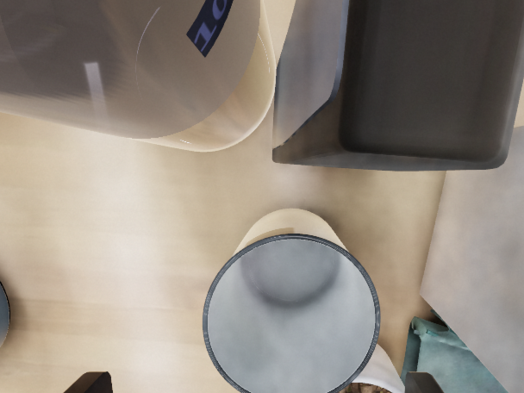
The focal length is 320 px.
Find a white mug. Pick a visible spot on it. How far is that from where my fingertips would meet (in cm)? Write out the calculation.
Where the fingertips would meet: pixel (264, 372), depth ≈ 10.7 cm
White mug: pixel (261, 317), depth ≈ 19.5 cm
Forward = object depth - fingertip depth = 19.5 - 10.7 = 8.8 cm
Right of the fingertips ≈ -1.1 cm
Down from the fingertips ≈ 0.6 cm
Straight-line distance = sqrt(forward^2 + right^2 + down^2) = sqrt(8.8^2 + (-1.1)^2 + 0.6^2) = 8.9 cm
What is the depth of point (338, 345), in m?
0.155
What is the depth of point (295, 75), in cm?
10.0
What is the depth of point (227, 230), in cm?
21.6
